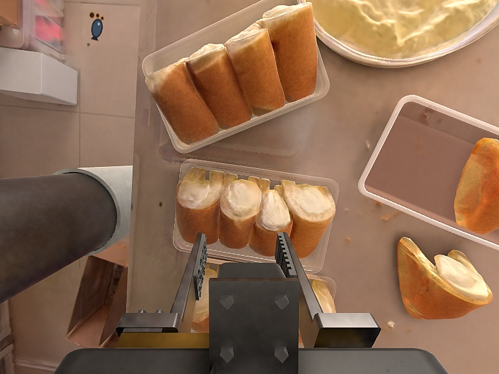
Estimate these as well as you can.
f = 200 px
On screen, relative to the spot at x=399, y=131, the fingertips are lower.
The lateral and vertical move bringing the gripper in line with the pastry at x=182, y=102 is 6.5 centimeters left and 9.2 centimeters up.
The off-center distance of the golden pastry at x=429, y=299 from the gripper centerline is 23.6 centimeters right.
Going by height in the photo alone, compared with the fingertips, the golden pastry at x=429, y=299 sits lower.
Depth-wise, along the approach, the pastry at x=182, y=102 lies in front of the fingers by 13.3 centimeters.
